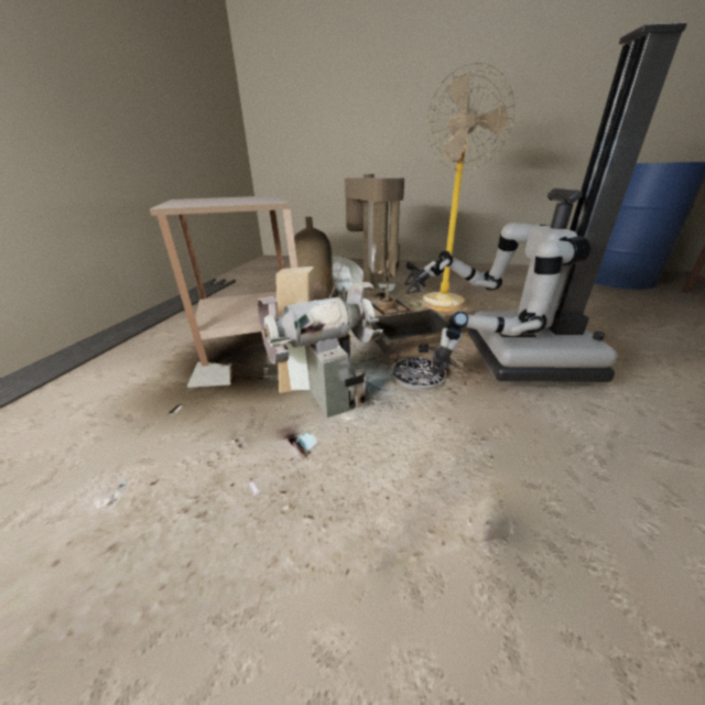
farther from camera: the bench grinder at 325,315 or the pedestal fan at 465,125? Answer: the pedestal fan
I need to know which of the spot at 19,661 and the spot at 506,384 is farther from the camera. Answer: the spot at 506,384
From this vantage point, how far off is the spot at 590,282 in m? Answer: 1.36 m
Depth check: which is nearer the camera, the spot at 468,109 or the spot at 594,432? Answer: the spot at 594,432
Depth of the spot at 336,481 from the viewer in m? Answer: 1.03 m
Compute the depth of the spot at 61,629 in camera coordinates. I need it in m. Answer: 0.71 m
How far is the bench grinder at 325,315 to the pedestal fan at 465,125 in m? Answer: 1.41 m
